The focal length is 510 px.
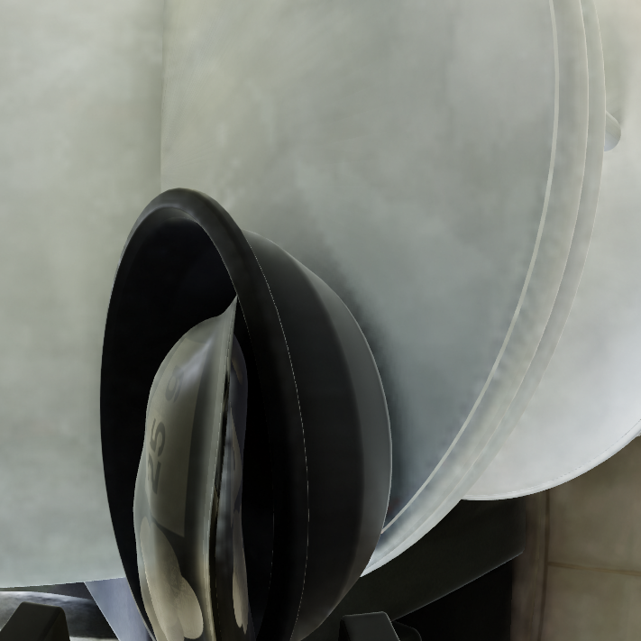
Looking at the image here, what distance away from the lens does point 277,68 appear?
0.671 ft

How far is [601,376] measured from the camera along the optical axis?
1.111 feet

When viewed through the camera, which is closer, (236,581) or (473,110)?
(236,581)

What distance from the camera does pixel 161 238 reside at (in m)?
0.188

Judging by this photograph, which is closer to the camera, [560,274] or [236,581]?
[236,581]

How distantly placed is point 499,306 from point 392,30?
0.315 feet

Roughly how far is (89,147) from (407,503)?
0.294 meters

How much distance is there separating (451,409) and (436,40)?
0.347 ft

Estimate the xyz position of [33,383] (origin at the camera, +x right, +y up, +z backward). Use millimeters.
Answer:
(-167, -39, -262)

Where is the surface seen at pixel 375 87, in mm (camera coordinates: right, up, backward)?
(20, 76, -155)

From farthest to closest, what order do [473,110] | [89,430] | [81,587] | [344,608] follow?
[81,587]
[344,608]
[89,430]
[473,110]

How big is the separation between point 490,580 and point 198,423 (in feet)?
2.644

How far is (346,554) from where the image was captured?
12.0 cm

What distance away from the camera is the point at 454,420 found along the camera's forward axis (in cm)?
13.1

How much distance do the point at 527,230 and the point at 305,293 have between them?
2.35 inches

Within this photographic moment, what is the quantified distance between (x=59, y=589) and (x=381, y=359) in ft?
3.385

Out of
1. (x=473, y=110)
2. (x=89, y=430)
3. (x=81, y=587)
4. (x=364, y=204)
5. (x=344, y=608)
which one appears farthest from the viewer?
(x=81, y=587)

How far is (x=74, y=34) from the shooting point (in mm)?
301

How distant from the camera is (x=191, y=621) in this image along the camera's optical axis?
0.067 m

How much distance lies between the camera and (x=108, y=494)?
22.5 cm

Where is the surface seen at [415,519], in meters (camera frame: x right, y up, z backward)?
(0.030, -0.060, -0.144)

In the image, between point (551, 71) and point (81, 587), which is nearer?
point (551, 71)

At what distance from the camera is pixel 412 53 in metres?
0.140
